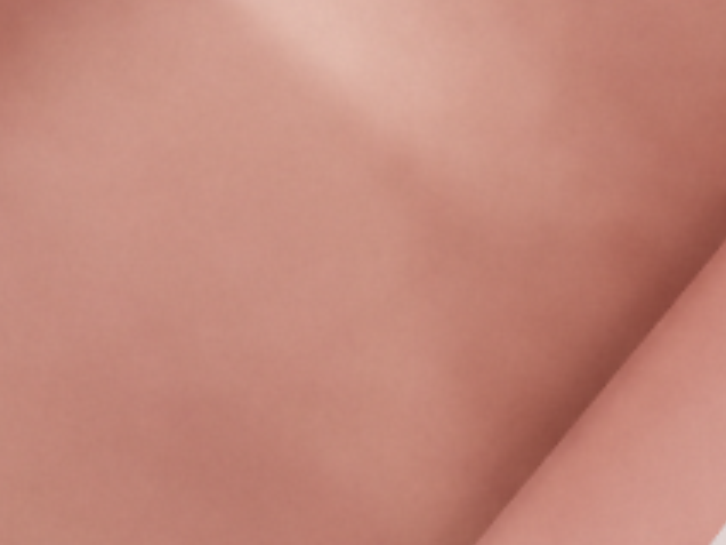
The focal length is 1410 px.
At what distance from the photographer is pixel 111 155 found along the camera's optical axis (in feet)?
0.56

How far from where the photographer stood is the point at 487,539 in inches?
6.35

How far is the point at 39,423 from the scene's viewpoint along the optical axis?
0.519ft

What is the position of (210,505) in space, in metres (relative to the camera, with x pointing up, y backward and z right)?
(-0.026, -0.160, -0.017)

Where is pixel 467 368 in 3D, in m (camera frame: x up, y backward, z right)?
(-0.011, -0.173, 0.012)

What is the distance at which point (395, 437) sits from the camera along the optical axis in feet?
0.55

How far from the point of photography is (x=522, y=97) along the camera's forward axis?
0.19 metres

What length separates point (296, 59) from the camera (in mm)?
181

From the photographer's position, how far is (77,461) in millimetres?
158

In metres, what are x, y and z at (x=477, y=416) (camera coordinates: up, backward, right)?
(-0.017, -0.172, 0.014)

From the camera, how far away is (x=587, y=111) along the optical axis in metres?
0.19

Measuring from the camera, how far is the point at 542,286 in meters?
0.18
